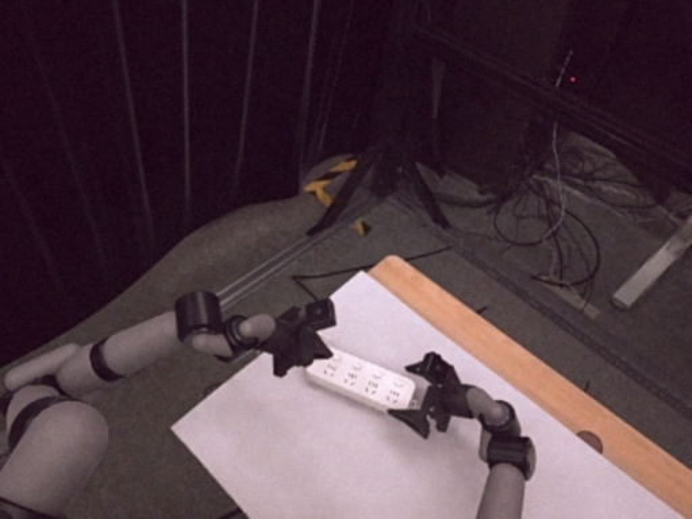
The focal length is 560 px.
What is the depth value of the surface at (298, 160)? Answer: 2.10 m
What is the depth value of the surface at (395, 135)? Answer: 2.02 m
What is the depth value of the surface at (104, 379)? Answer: 0.82 m
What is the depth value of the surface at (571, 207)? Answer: 2.31 m
